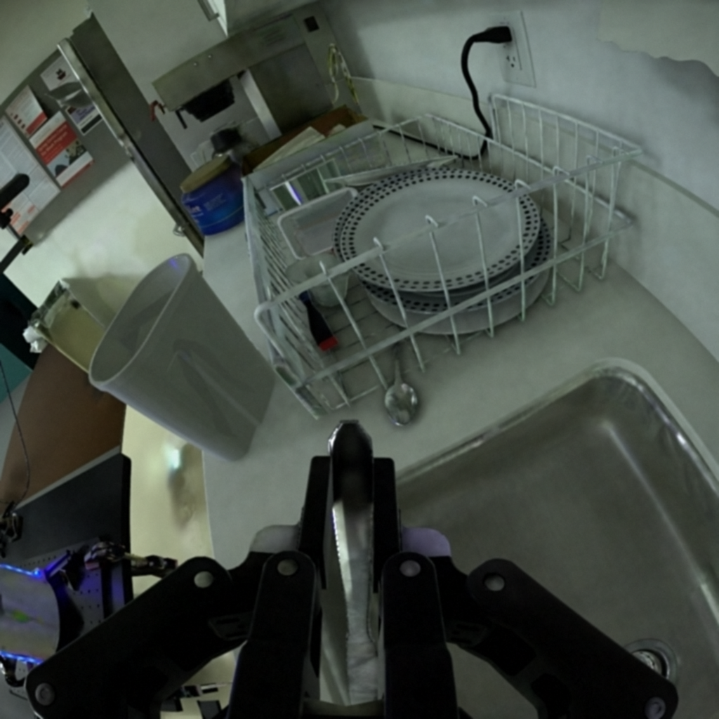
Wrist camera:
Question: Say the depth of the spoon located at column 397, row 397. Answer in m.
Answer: 0.396 m

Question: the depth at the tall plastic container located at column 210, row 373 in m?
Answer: 0.350 m

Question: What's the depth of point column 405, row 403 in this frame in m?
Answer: 0.391 m

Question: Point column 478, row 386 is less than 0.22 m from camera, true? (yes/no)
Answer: no

